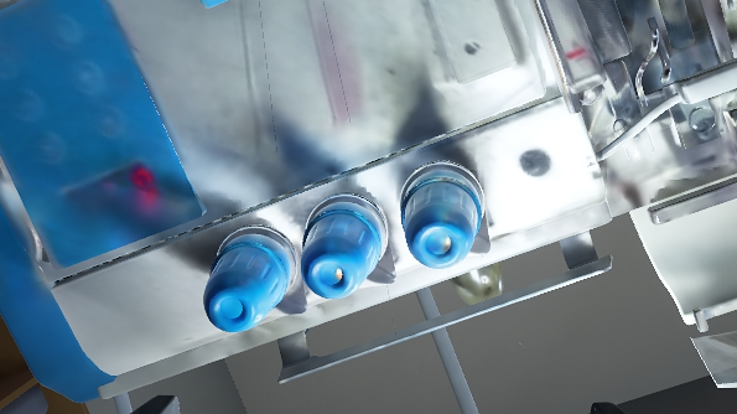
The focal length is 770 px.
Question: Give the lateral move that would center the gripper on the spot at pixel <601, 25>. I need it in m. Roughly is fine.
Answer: 0.06 to the right

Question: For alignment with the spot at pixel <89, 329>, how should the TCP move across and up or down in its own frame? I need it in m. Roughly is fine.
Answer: 0.10 to the left / 0.07 down

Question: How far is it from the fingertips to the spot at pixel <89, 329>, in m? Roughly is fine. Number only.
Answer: 0.17

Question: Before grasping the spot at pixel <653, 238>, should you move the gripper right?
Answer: yep

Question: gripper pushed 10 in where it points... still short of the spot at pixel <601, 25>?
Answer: nope

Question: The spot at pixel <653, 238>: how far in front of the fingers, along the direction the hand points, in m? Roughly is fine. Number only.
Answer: 0.13

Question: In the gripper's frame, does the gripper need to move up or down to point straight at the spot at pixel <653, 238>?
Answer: down

